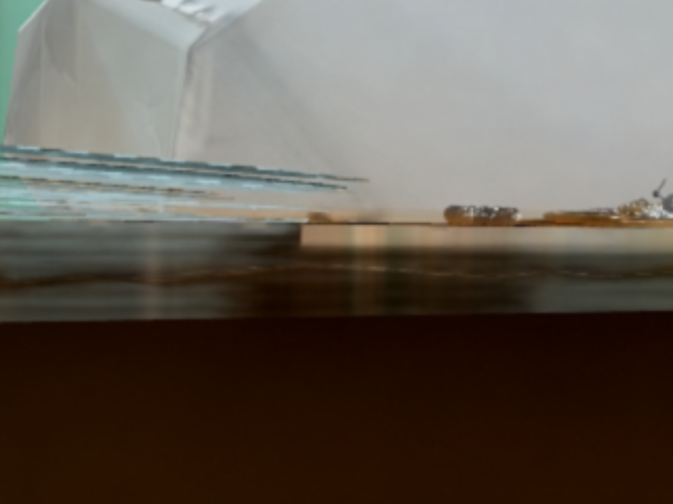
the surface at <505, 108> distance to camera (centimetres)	60.6
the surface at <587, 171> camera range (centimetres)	62.6
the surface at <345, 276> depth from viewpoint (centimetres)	29.2
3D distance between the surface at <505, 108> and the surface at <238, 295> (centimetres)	35.2
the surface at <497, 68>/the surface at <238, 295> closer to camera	surface at <238, 295>
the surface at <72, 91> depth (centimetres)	64.2
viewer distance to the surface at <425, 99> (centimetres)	58.7
